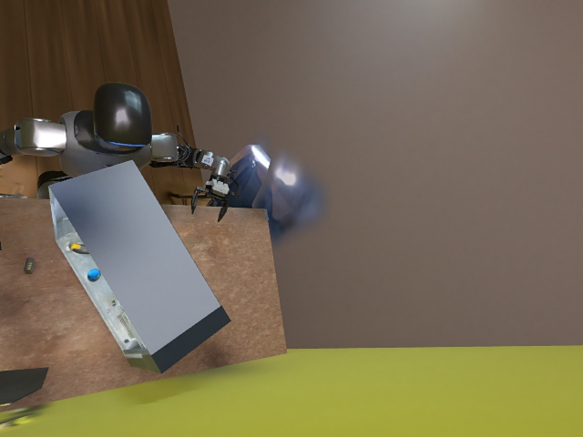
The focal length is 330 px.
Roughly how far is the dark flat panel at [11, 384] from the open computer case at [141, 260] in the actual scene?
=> 41.8 centimetres.
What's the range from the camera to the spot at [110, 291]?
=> 100.5 centimetres.
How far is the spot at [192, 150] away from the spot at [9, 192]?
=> 107.2 centimetres.
